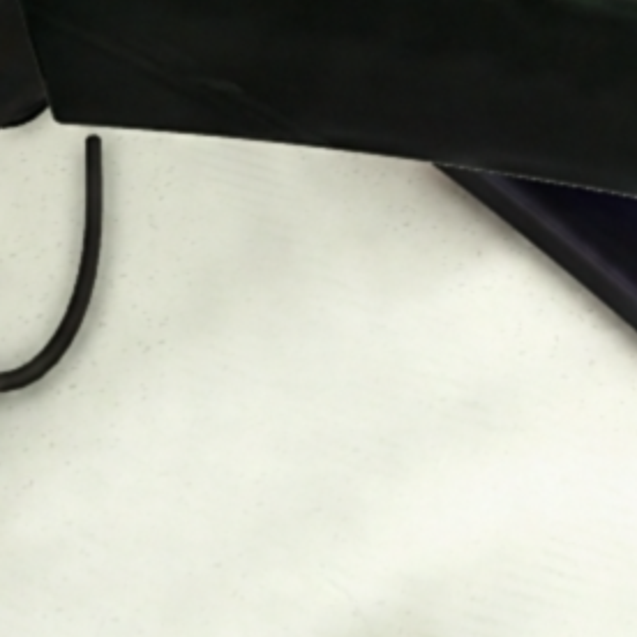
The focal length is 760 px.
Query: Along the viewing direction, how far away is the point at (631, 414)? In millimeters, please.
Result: 224
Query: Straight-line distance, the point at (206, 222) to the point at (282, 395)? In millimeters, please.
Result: 76
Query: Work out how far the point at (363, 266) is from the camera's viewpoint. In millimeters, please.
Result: 256
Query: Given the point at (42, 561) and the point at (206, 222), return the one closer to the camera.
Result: point at (42, 561)
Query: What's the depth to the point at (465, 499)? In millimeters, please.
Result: 208
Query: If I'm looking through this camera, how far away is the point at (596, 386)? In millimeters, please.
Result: 230
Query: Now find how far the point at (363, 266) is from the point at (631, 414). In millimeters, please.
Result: 102
